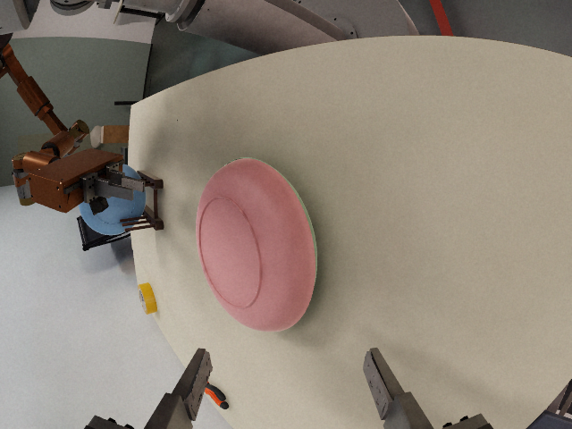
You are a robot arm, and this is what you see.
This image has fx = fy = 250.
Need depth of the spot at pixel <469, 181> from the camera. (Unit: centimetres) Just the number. 13.7
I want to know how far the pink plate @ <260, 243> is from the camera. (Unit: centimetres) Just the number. 21.0
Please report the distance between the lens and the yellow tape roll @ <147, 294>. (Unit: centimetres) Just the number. 74.7
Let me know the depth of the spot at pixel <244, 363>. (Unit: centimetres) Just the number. 37.6
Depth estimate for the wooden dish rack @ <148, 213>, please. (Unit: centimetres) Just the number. 60.2
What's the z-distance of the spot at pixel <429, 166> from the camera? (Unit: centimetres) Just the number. 15.7
